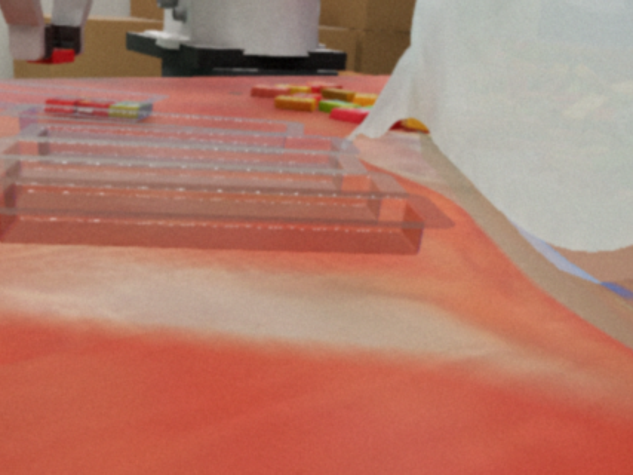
depth diff the spot at x=223, y=316 - the spot at x=283, y=431: 4.8cm
depth reading for the spot at x=298, y=51: 84.5cm
distance from camera to the spot at x=516, y=465: 13.9cm
the spot at x=294, y=355 distance from lens: 17.5cm
